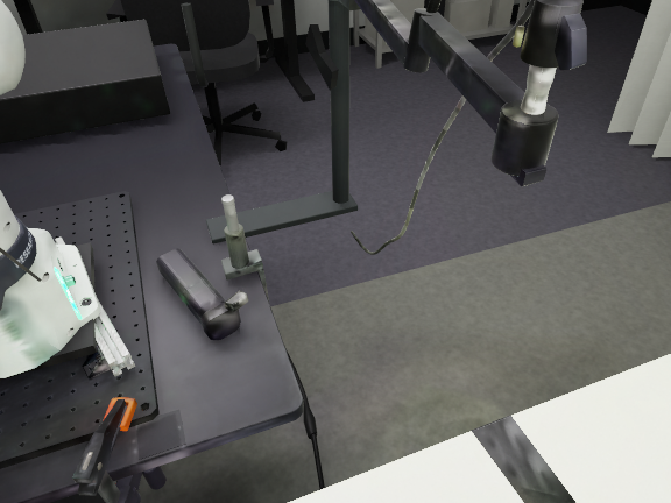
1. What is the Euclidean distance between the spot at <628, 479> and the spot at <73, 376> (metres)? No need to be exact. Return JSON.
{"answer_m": 0.6}
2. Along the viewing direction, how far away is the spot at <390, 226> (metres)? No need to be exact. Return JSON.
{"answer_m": 2.1}
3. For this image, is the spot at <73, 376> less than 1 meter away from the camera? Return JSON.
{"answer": true}
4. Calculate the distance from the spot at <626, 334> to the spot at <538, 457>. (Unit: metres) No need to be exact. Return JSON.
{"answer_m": 1.3}
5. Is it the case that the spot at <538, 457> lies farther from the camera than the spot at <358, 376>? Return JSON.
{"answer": false}
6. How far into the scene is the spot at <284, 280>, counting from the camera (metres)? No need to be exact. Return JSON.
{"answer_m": 1.9}
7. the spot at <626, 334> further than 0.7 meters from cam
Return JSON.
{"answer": true}
